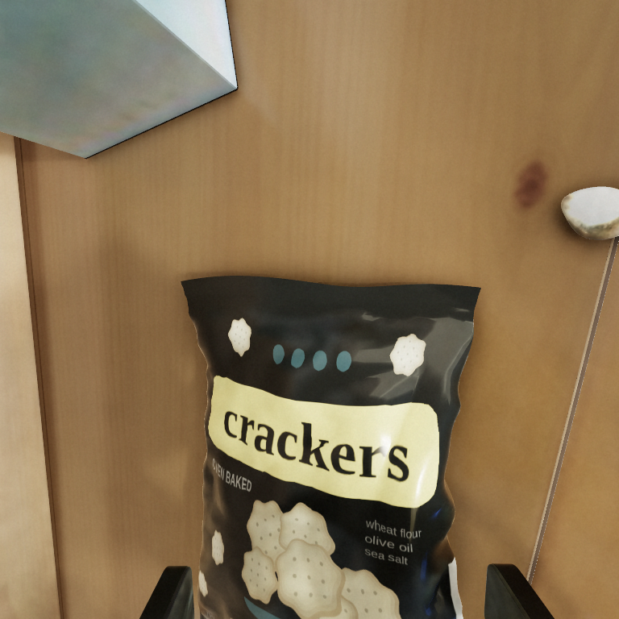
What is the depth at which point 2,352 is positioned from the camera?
7.60 inches

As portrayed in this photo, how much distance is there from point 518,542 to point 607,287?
0.097m

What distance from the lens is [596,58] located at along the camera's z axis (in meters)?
0.084

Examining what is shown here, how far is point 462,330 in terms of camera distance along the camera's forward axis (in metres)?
0.101

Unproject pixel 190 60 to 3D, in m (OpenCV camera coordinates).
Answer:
(-0.044, -0.092, 0.108)

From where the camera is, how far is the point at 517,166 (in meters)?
0.094

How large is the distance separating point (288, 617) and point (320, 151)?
6.35 inches

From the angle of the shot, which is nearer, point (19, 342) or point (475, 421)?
point (475, 421)

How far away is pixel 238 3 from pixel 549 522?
23.5 centimetres

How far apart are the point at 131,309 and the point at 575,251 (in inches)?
8.09

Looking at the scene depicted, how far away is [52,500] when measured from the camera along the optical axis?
237 millimetres

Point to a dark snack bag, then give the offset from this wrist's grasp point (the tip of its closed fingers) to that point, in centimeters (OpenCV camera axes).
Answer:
(312, 370), offset (-0.8, -6.1, 0.2)

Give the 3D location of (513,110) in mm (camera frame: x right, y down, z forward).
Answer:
(65, -63, 93)

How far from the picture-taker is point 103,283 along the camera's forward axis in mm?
178

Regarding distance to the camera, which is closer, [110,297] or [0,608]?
[110,297]

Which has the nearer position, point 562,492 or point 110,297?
point 562,492

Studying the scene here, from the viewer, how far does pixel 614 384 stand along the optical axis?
92 millimetres

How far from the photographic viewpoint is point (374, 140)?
4.30 inches
